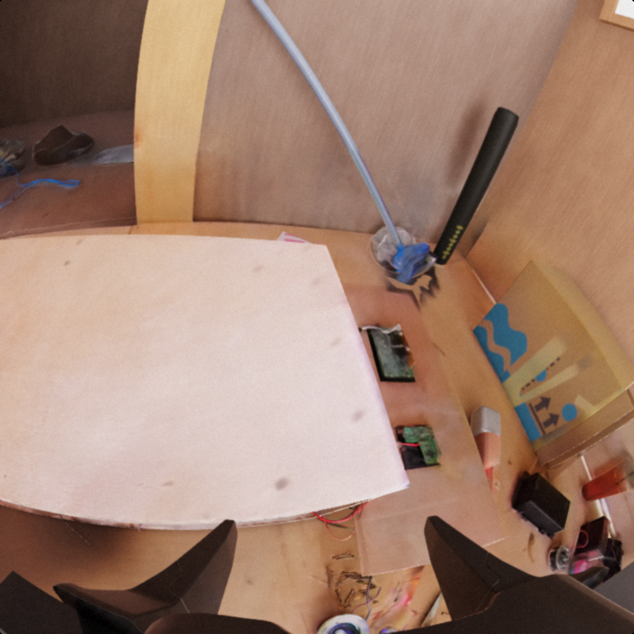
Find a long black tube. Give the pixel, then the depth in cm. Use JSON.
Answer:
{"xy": [503, 116], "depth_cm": 57.3}

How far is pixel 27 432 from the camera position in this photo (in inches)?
5.91

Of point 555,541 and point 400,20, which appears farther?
point 400,20

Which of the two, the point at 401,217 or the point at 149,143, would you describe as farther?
the point at 401,217

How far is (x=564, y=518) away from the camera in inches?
16.31

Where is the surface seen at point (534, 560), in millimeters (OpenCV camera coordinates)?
(458, 513, 385)

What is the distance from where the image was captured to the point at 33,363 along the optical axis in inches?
7.25

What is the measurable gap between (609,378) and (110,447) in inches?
31.00

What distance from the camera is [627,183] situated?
46.0cm

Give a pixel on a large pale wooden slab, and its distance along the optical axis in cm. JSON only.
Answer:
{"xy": [148, 436], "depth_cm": 18.8}

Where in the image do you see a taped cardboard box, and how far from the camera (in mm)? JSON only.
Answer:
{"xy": [584, 387], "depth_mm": 477}

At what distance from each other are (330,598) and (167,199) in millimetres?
930

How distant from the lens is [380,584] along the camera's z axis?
1.121 feet

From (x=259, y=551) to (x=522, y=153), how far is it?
1274 mm

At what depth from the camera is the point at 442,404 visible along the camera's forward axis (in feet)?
1.738

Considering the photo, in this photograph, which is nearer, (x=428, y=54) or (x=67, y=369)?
(x=67, y=369)

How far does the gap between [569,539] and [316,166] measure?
1179 millimetres

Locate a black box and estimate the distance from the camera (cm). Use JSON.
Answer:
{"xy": [542, 511], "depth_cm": 42.2}

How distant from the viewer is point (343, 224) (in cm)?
94.6

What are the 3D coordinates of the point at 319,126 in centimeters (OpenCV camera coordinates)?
(0.5, -48.6, 68.4)

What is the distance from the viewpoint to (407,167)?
32.72 inches
